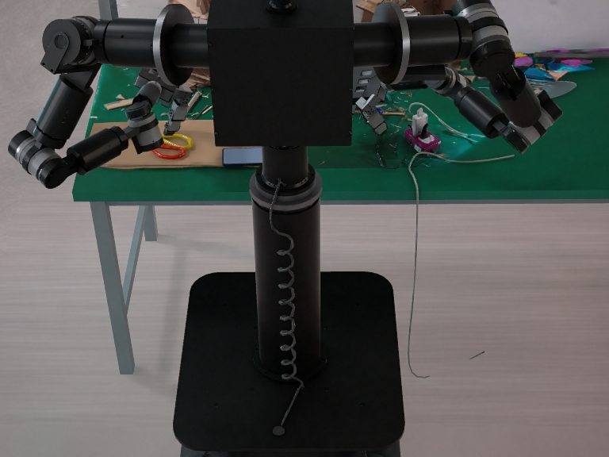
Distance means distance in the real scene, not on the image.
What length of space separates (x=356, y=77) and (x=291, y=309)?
664 millimetres

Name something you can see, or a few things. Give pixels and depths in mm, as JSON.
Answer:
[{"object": "scissors", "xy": [170, 146], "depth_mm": 2908}, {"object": "magenta power strip", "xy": [434, 144], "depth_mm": 2886}, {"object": "white charger plug", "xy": [419, 118], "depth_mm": 2877}]

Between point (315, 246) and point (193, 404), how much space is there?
525mm

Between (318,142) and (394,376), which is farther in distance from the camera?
(394,376)

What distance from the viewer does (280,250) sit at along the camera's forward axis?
94.36 inches

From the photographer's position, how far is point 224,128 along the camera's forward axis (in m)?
2.21

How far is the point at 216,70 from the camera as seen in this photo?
83.70 inches

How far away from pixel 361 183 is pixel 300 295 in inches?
16.43

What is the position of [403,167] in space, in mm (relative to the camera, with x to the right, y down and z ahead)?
(263, -162, 2852)

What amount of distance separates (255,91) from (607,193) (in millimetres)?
1092

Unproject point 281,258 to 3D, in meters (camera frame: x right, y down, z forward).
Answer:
(-0.052, 0.068, 2.451)

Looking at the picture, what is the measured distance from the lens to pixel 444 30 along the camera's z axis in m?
2.19

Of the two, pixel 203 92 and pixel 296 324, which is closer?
pixel 296 324

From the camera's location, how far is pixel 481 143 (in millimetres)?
2936

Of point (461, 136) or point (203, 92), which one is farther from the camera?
point (203, 92)

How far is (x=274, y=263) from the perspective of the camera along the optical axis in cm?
246.7

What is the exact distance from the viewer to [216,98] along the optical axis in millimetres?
2168

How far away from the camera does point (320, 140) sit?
2.23 meters
